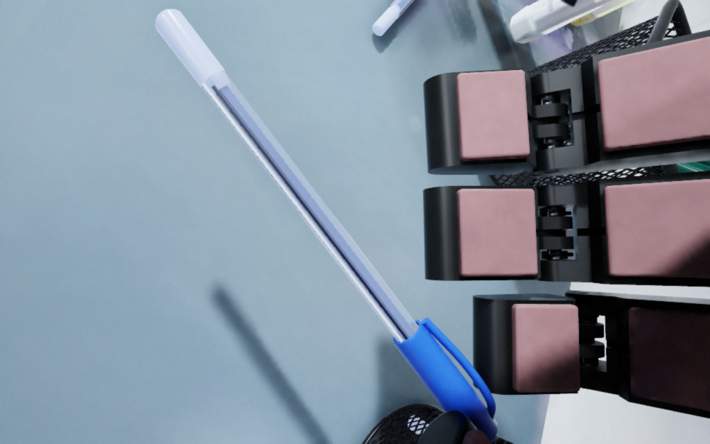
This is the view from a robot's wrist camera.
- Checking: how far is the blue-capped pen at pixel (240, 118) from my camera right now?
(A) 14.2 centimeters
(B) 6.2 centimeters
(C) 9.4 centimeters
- (C) 9.4 centimeters
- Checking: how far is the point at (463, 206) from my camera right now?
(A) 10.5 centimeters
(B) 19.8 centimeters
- (A) 10.5 centimeters
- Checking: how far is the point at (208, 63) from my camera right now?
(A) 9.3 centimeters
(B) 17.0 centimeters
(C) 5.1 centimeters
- (A) 9.3 centimeters
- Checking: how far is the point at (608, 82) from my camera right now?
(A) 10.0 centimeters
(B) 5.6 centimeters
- (A) 10.0 centimeters
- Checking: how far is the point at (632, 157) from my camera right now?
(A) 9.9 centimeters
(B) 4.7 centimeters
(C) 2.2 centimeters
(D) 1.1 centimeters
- (A) 9.9 centimeters
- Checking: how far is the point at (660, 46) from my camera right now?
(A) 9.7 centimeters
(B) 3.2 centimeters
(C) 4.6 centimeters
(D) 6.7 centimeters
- (A) 9.7 centimeters
